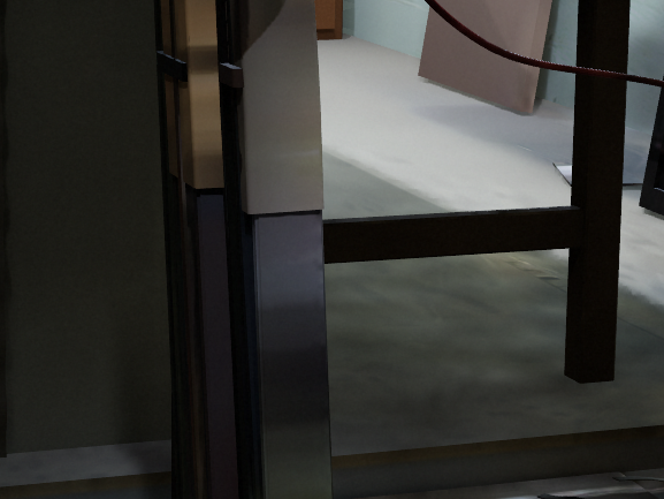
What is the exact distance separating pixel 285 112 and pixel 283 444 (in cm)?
32.4

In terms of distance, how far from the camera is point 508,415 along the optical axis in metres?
2.853

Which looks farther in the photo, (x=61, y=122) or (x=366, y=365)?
(x=366, y=365)

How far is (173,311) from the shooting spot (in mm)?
2490

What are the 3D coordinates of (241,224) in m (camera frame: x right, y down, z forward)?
(-0.089, -0.025, 2.306)

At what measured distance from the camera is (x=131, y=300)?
8.796 feet

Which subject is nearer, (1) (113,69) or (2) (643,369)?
(1) (113,69)

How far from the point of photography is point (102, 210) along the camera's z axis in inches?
104.23

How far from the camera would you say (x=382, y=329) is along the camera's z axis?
3286mm

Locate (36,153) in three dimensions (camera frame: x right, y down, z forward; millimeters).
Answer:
(-328, -106, 2608)

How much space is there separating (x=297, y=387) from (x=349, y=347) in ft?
2.872

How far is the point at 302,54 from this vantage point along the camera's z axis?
7.534ft

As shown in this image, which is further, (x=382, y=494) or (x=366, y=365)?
(x=366, y=365)

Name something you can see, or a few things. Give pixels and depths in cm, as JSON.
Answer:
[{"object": "red hose", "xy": [432, 1], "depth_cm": 249.8}]

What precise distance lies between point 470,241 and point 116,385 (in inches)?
19.80

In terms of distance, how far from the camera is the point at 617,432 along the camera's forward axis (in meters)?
2.802

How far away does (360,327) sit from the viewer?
3.291 meters

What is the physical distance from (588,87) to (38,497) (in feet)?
2.878
